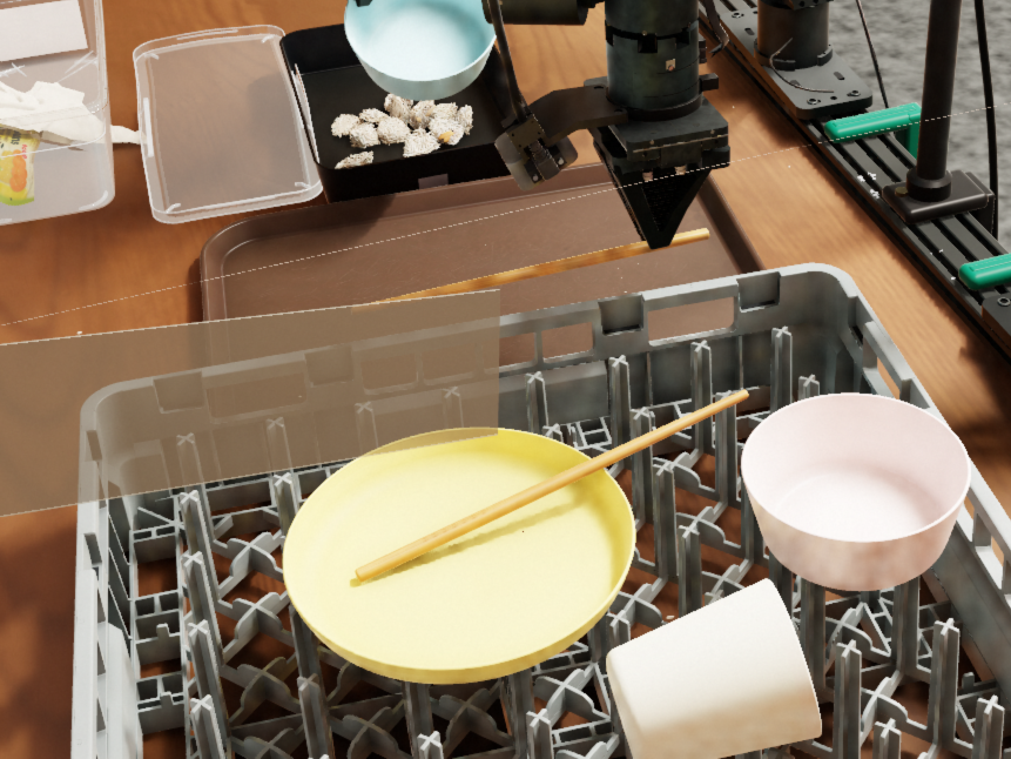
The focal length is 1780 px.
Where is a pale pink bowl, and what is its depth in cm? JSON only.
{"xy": [801, 465], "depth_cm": 98.5}
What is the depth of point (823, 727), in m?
0.963
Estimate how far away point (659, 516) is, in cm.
101.8
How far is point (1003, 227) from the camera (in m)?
2.763
